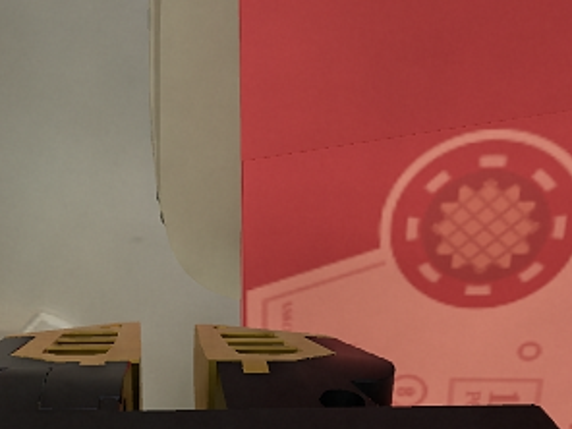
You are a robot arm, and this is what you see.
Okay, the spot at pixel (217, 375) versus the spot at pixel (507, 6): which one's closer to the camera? Pretty sure it's the spot at pixel (217, 375).
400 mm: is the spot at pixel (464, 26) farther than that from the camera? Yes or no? No.
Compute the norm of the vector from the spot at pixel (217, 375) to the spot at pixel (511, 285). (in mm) Somewhere around 150 mm.
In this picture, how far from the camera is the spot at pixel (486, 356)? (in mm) Maybe 251 mm.
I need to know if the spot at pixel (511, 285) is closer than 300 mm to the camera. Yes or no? Yes.
